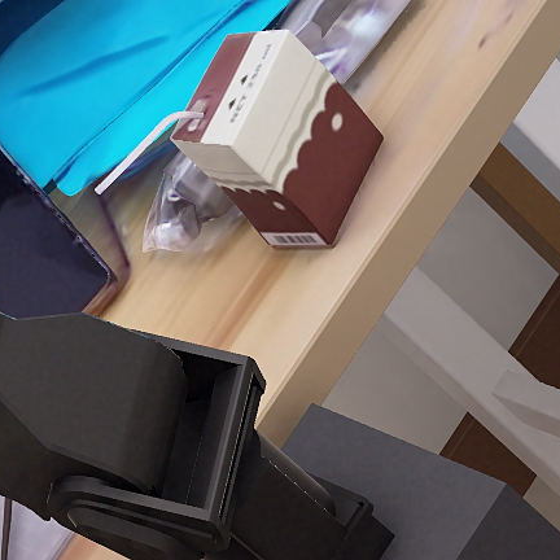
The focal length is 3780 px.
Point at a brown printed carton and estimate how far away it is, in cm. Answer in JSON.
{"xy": [267, 99], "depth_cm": 174.2}
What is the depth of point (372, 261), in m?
1.751
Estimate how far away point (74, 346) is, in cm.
157.7
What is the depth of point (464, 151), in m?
1.766
